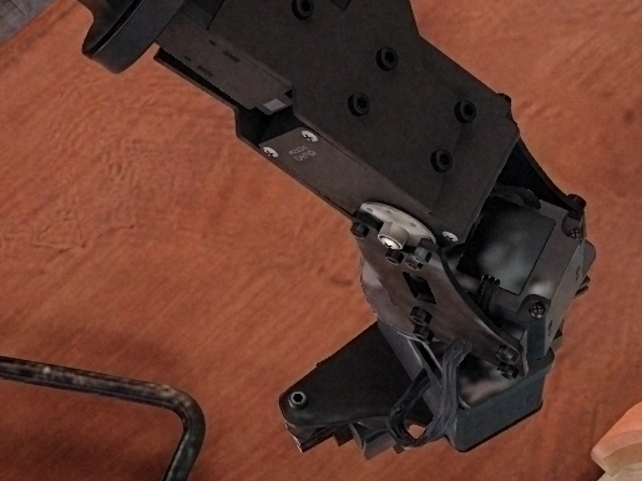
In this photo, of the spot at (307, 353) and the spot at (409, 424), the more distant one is the spot at (307, 353).
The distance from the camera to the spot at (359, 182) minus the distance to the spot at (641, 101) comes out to -12 inches.
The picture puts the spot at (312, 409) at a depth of 20 inches.
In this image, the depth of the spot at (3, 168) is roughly 27 inches.
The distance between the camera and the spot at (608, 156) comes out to 28 inches.
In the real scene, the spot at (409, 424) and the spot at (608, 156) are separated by 9 inches, point to point.
